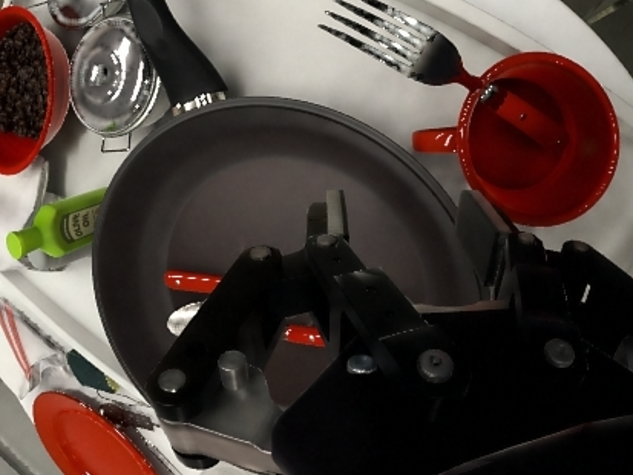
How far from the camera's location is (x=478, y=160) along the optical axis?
270 mm

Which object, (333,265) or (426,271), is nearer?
(333,265)

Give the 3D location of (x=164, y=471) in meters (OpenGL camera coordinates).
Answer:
(-0.202, -0.311, -0.478)

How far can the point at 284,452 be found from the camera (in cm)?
6.5

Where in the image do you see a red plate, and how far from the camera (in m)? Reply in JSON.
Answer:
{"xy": [94, 452], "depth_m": 0.512}

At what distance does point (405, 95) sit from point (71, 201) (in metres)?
0.274

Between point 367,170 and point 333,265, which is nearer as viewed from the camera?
point 333,265

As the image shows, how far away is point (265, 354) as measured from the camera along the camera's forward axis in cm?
11.2

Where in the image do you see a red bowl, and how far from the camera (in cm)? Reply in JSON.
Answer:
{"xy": [2, 153], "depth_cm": 34.3}

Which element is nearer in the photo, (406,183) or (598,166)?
(598,166)

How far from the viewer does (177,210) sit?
34.1 cm

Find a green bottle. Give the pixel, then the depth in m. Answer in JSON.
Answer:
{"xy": [71, 233], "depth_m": 0.303}

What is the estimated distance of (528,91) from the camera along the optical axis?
0.248 m

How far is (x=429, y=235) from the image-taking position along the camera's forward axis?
28.5 cm

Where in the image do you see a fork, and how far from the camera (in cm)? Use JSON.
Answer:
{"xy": [445, 60], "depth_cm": 16.9}

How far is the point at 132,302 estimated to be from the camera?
0.354 m

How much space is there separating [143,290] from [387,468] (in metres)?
0.345

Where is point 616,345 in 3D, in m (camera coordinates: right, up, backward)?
(0.085, -0.031, -0.096)

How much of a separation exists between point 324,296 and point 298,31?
228 mm

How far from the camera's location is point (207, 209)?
0.333 m

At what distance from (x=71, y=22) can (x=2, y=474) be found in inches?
57.92
